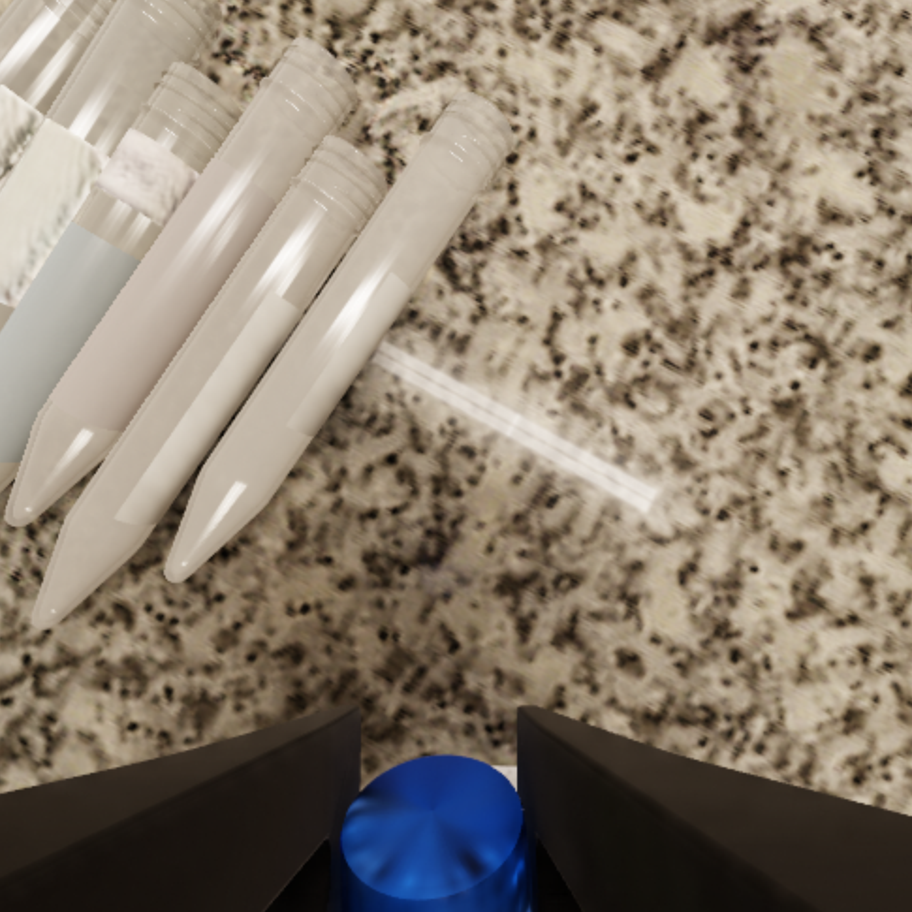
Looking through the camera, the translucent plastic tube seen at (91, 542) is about 10 centimetres away.
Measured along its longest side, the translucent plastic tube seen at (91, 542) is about 12 centimetres.
